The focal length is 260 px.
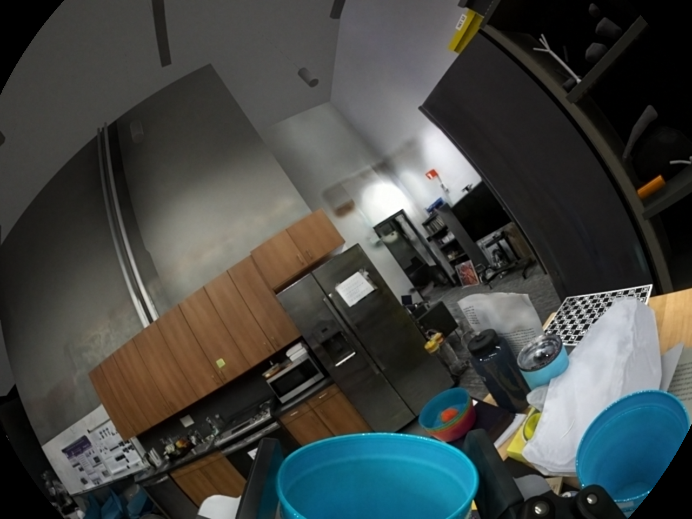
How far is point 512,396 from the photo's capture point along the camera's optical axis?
424 millimetres

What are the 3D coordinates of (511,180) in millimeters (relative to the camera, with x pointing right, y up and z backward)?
(583, 279, -775)

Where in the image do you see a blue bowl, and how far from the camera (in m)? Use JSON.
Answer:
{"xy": [451, 398], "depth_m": 0.524}

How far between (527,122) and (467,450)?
92.7 cm

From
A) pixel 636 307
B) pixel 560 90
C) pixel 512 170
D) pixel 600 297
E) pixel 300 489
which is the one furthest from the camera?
pixel 512 170

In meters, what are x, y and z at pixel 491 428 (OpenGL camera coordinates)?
(0.287, -0.333, -0.390)

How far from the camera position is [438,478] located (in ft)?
0.28

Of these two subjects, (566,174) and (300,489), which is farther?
(566,174)

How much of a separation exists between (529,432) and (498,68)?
0.96 m

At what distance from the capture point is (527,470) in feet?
0.88

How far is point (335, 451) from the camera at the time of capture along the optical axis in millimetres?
102

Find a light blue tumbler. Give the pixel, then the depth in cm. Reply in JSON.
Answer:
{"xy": [537, 360], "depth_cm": 33.3}

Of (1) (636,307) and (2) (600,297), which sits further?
(2) (600,297)

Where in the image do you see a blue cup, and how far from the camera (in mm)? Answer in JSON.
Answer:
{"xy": [587, 436], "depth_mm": 86}

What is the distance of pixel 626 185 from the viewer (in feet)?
1.45

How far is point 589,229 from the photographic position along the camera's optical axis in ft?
1.98

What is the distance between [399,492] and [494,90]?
99.8 centimetres

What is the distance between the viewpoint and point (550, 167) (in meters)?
0.64

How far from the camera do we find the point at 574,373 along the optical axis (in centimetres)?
27.3

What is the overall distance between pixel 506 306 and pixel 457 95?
0.76 m
